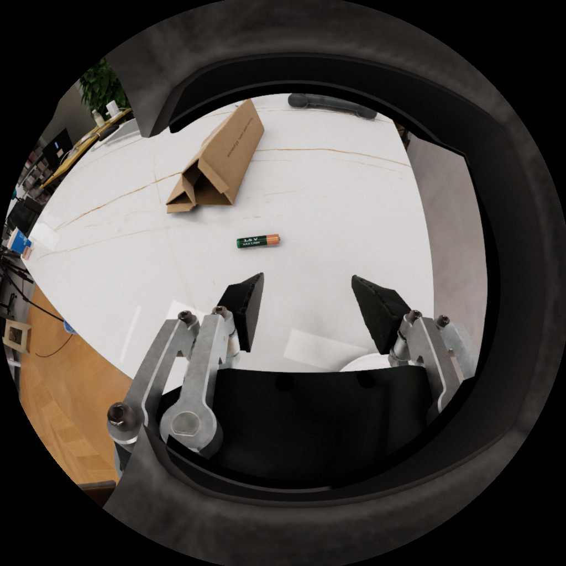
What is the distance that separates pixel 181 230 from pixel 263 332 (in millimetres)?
161

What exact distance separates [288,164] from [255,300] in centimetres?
23.7

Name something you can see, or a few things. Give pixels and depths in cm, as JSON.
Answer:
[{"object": "brown cardboard box", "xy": [237, 147], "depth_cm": 21.7}, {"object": "battery", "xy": [272, 240], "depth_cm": 19.5}, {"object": "silver laptop", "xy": [132, 126], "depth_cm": 40.1}]

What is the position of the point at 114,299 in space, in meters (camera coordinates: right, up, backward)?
(-0.215, -0.022, -0.190)

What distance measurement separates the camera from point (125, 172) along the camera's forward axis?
29.8 centimetres

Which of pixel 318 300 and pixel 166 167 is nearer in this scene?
pixel 318 300

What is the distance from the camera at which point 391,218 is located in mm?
213

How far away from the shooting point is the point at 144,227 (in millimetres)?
227

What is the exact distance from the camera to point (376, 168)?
249 millimetres

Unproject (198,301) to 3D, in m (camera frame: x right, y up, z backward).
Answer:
(-0.084, -0.018, -0.186)

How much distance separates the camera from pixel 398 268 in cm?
18.9

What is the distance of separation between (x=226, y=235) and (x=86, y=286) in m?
0.247

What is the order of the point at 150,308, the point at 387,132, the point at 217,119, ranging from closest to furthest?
1. the point at 150,308
2. the point at 387,132
3. the point at 217,119

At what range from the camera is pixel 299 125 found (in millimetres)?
304

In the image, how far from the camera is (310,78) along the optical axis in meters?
0.009

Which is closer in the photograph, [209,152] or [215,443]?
[215,443]

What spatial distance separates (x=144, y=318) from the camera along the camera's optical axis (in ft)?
0.594

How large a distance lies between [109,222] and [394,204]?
45.2 centimetres
